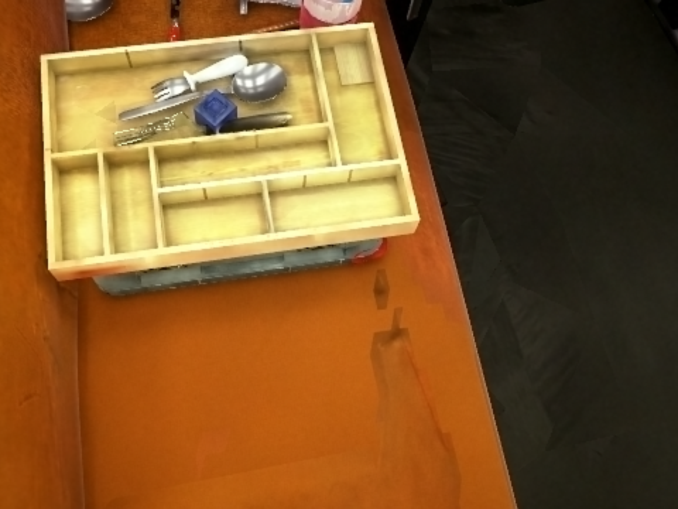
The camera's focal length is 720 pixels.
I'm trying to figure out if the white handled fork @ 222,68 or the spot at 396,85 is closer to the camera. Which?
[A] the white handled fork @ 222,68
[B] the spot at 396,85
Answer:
A
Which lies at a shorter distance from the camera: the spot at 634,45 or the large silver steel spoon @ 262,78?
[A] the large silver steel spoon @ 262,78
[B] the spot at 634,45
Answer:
A
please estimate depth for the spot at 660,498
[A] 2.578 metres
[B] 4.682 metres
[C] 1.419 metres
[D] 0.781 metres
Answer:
C
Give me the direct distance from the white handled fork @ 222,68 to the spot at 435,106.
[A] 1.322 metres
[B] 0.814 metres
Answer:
B
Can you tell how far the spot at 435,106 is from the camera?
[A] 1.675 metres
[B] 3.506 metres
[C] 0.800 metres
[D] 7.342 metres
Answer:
A
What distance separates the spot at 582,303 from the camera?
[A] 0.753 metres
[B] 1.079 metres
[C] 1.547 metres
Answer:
C
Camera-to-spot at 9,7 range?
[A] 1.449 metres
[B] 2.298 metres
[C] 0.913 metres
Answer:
C
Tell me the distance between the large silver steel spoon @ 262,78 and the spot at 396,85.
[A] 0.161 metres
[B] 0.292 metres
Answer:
B
